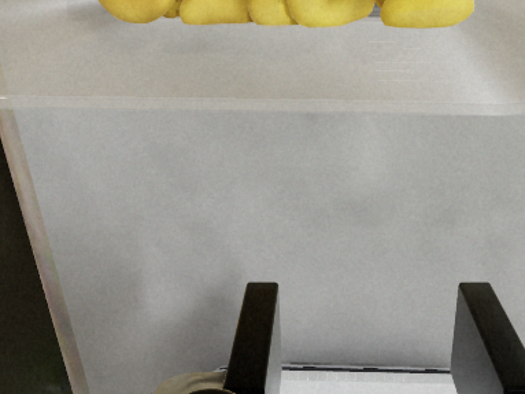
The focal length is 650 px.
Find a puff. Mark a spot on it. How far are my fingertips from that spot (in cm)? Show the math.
Where the fingertips would meet: pixel (368, 322), depth ~ 13.6 cm
Puff: pixel (200, 8), depth ~ 23.1 cm
Ahead = object depth - fingertip depth = 23.1 - 13.6 = 9.5 cm
Right of the fingertips ~ -5.4 cm
Down from the fingertips ~ -10.3 cm
Straight-line distance = sqrt(ahead**2 + right**2 + down**2) = sqrt(9.5**2 + (-5.4)**2 + (-10.3)**2) = 15.0 cm
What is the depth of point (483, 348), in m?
0.111
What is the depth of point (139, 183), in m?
0.298
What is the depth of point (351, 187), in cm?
29.7
